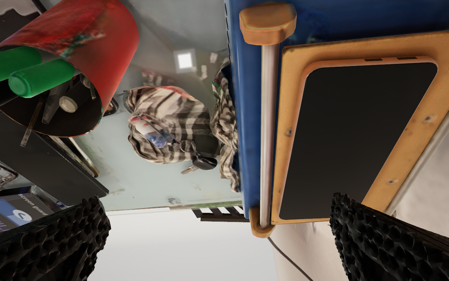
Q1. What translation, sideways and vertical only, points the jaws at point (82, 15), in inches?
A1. Correction is 3.7 inches to the left and 3.0 inches up.

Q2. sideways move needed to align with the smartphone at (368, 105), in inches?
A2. Best guess: 3.5 inches to the right.

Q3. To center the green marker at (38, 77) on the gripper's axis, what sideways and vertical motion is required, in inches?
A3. Move 3.4 inches to the left and 1.9 inches up.

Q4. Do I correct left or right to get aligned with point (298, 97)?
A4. Point (298, 97)? right.

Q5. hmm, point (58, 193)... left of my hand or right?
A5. Left, judging by the image.

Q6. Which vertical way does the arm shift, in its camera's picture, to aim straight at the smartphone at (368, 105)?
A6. Needs to go up.

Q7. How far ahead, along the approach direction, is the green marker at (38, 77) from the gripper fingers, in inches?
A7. Around 1.5 inches to go.

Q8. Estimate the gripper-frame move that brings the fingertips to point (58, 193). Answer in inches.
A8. Using the gripper's own axes, the move from the fingertips to point (58, 193) is 9.2 inches to the left, 5.7 inches down and 8.8 inches forward.

